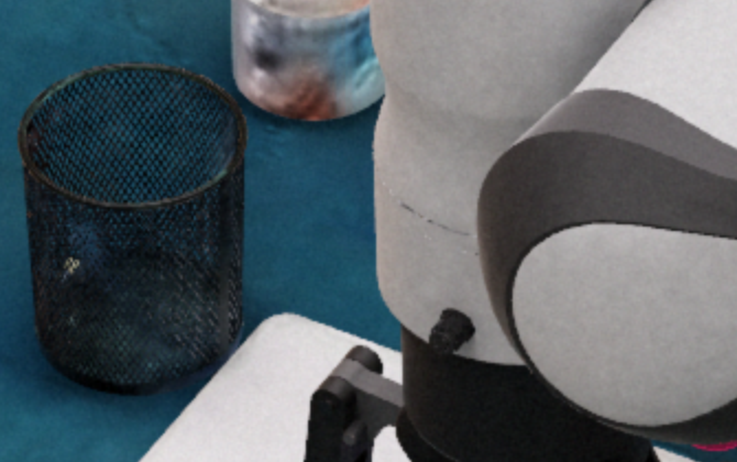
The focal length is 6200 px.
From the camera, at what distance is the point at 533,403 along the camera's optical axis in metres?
1.80

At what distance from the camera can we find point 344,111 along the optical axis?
2585 mm

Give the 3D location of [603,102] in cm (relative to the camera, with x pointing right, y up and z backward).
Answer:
(6.2, 3.4, -164.3)

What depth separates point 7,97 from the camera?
2.60 metres

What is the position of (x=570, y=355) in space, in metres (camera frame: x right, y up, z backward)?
(0.054, -0.033, -1.642)

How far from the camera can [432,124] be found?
1.75 m

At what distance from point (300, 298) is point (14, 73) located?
189 millimetres

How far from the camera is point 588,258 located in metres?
1.62

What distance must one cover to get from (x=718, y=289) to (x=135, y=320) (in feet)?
2.73

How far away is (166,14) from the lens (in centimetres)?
264.3

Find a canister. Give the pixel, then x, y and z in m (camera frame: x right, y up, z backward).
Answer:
[309, 89], at (-0.025, 0.059, -2.575)

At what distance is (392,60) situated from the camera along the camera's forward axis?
5.721 ft

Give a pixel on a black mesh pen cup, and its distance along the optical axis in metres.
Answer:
(102,313), 2.491 metres

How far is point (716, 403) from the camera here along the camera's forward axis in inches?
64.60
